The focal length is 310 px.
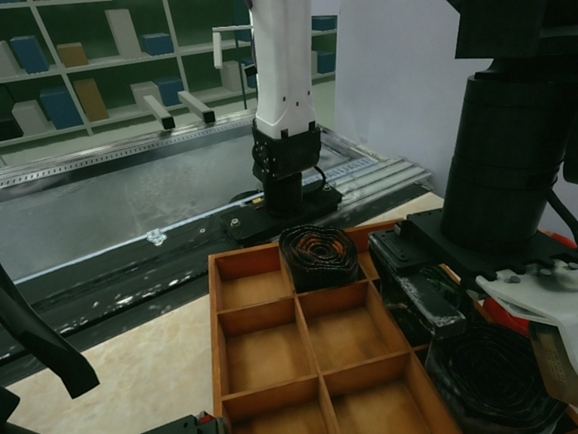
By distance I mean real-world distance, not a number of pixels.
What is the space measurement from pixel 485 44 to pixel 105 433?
0.400m

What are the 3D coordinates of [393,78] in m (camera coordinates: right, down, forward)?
(0.209, -0.275, 0.616)

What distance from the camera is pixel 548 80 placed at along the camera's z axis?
149mm

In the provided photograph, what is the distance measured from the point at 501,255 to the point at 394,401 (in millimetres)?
170

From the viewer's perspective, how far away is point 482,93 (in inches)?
6.59

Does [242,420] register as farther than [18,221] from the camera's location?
No

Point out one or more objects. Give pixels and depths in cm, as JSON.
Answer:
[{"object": "black spiral coil", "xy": [335, 264], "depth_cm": 32.9}]

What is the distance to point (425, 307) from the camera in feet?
0.645

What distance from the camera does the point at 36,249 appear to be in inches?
21.13

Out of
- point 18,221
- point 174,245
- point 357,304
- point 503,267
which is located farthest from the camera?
point 18,221

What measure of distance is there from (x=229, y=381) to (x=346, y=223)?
0.291 m

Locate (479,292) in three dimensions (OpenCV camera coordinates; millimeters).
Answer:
(114, 45, 184)

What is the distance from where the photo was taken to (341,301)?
346mm

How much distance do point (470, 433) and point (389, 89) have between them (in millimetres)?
593

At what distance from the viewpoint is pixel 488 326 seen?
26.1 centimetres

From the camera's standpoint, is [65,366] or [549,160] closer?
[65,366]

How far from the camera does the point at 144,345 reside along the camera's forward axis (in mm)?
345

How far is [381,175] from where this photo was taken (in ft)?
2.012
